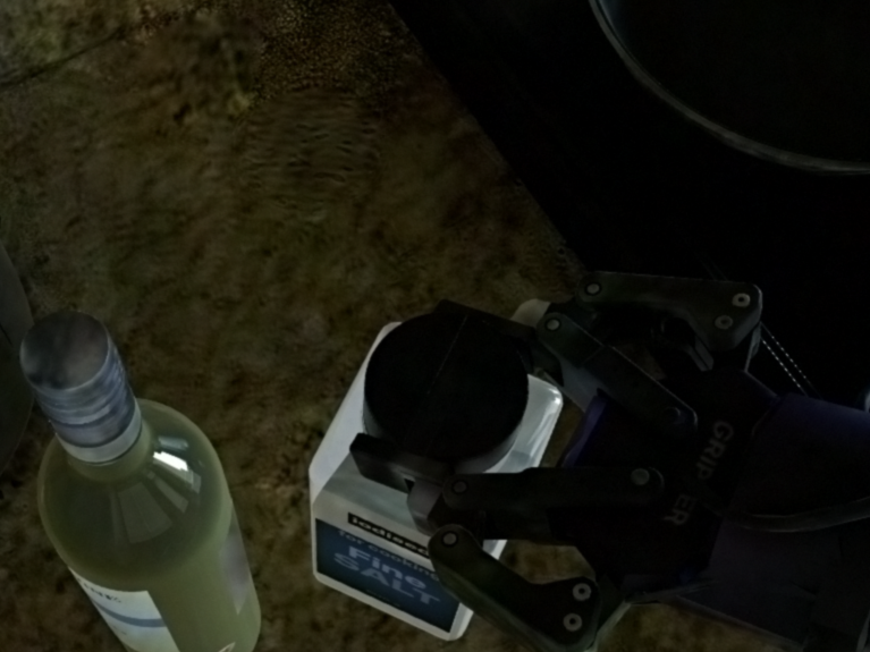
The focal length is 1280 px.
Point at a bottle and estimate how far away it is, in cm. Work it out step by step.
Location: (116, 535)
Edge pixels: (73, 574), (237, 516)
Size in pixels = sqrt((237 - 73)^2 + (574 - 516)^2) = 174 px
Actual size: about 7.0 cm
Depth = focal length * actual size / size in pixels = 1280 * 7.0 / 174 = 51.5 cm
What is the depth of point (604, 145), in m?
0.696
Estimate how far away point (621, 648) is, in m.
0.658
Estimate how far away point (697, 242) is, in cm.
68.0
